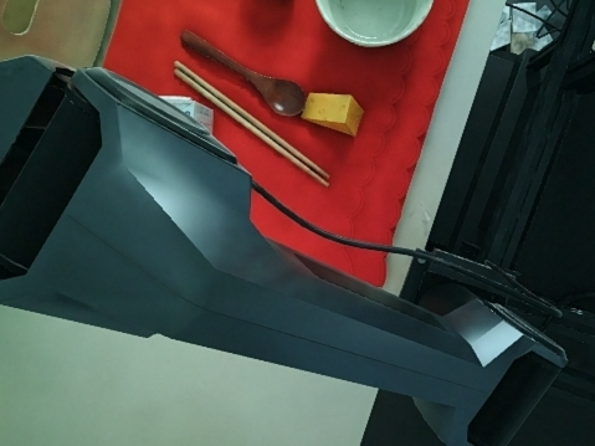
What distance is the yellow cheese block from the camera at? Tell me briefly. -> The yellow cheese block sits 0.36 m from the camera.
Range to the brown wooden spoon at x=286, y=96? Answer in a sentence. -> Along the camera's viewing axis, the brown wooden spoon at x=286, y=96 is 0.40 m out.
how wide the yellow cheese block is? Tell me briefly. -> Width-wise, the yellow cheese block comes in at 0.04 m.
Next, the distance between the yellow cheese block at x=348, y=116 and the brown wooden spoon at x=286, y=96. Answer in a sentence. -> As the crow flies, the yellow cheese block at x=348, y=116 to the brown wooden spoon at x=286, y=96 is 0.09 m.
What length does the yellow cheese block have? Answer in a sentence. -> From one end to the other, the yellow cheese block is roughly 0.07 m.
